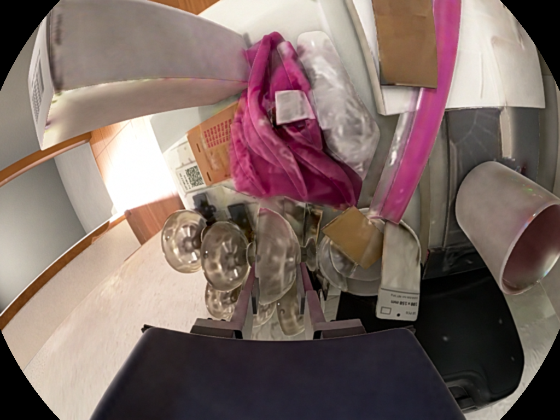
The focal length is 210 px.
> Need depth of the magenta cloth at (281, 93) from the camera. Use a full sentence.
Looking through the camera, the magenta cloth at (281, 93) is about 16.9 centimeters away.
> Could you figure out which of the long pink strip at (392, 182) and the pale pink mug at (499, 225) is farther away? Use a full sentence.
In terms of distance to the camera, between the long pink strip at (392, 182) and the pale pink mug at (499, 225) the larger belongs to the long pink strip.
> Checking: how far is the flat brown rectangle at (398, 65) from the smoky goblet at (280, 257)? Use a full sentence.
Measured point to point, the flat brown rectangle at (398, 65) and the smoky goblet at (280, 257) are 18.3 centimeters apart.
> From the camera, how far is the smoky goblet at (280, 257)? Use a full sentence.
The estimated depth of the smoky goblet at (280, 257) from the camera is 16.8 centimeters.
> Can you tell me which is farther away, the spot at pixel (254, 255) or the flat brown rectangle at (398, 65)? Use a full sentence.
For the spot at pixel (254, 255) versus the flat brown rectangle at (398, 65), the deeper object is the spot at pixel (254, 255).
> The spot at pixel (225, 58) and the spot at pixel (276, 162): which one is nearer to the camera? Use a full sentence.
Of the two, the spot at pixel (225, 58) and the spot at pixel (276, 162), the one nearest the camera is the spot at pixel (225, 58).
> Give the depth of the spot at pixel (377, 274) relative to the camera. Use a full sentence.
From the viewpoint of this photo, the spot at pixel (377, 274) is 22.7 centimeters away.
